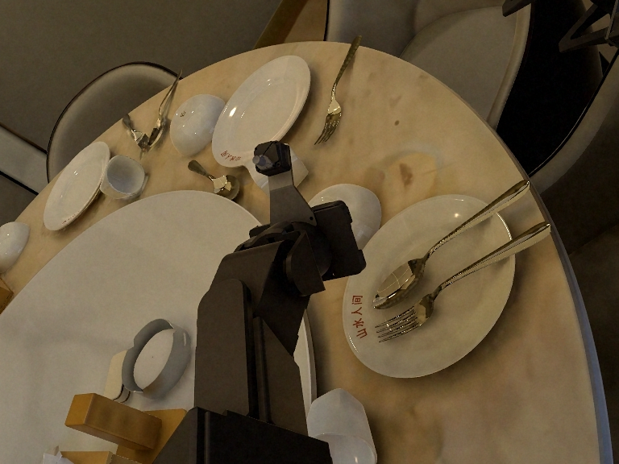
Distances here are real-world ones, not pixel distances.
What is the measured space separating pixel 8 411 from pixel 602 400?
0.95 metres

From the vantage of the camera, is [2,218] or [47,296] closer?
[47,296]

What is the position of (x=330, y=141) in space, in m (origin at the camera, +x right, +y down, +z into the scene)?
(0.029, -0.123, 1.015)

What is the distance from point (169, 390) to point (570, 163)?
0.59 metres

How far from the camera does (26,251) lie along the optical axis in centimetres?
154.3

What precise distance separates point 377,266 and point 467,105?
221 mm

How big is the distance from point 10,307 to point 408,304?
0.92 metres

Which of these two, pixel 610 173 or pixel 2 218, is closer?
pixel 610 173

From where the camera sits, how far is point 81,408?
0.85 m

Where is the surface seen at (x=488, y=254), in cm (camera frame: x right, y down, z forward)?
(17.0, 2.1, 70.9)

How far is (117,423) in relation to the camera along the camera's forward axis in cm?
86.0

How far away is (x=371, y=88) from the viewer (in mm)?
1012

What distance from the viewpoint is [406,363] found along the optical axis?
2.368 ft

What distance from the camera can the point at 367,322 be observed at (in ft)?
2.58

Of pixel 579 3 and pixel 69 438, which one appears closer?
pixel 69 438

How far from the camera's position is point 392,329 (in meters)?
0.77

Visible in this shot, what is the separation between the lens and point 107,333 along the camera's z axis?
111.3 centimetres

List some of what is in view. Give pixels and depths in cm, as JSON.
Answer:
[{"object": "silver fork", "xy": [334, 112], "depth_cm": 103.6}, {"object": "white cup", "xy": [131, 172], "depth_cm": 135.3}, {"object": "white plate", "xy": [275, 82], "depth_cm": 117.8}, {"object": "ashtray", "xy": [166, 362], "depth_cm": 91.6}, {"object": "upright brown block", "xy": [136, 429], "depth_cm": 87.7}, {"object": "silver spoon", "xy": [405, 273], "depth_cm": 78.6}]
